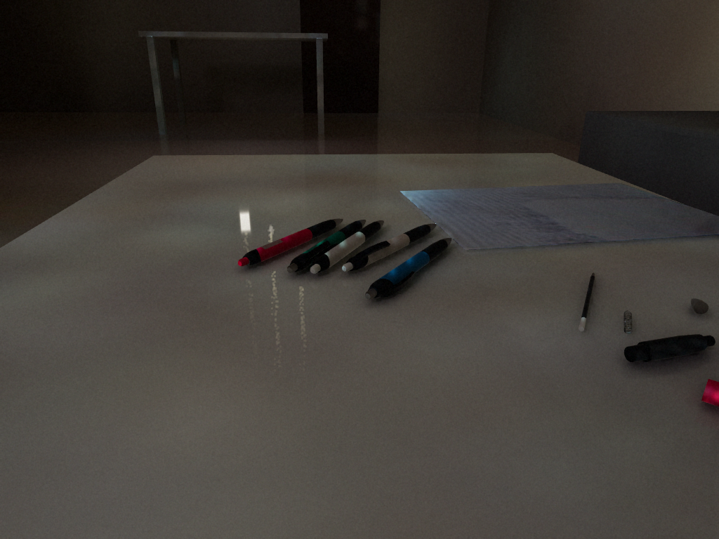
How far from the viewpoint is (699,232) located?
0.478 m

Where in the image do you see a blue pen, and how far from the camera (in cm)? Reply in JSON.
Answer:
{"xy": [386, 285], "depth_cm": 34.4}

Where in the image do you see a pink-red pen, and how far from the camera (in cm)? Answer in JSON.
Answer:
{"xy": [330, 224], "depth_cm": 47.1}

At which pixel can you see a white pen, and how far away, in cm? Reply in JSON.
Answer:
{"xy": [321, 262], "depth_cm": 38.0}

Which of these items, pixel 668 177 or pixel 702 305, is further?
pixel 668 177

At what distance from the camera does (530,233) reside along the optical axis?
1.547 feet

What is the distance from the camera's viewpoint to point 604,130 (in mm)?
1388

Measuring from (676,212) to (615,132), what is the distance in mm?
913

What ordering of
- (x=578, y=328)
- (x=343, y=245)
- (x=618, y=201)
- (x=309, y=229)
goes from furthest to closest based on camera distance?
(x=618, y=201)
(x=309, y=229)
(x=343, y=245)
(x=578, y=328)

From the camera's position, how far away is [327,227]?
0.467 meters

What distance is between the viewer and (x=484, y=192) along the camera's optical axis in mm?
616

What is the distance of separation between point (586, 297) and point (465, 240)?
13.1cm

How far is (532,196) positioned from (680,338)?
0.346 meters

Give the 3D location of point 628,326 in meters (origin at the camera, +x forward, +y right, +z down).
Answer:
(0.301, 0.157, 0.034)

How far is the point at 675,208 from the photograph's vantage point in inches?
21.86

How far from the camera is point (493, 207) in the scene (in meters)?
0.555

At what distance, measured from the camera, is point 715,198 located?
100.5cm

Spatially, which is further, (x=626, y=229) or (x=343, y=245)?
(x=626, y=229)

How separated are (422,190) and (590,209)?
0.189m

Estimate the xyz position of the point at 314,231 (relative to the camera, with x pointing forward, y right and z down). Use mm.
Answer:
(451, -40, -34)
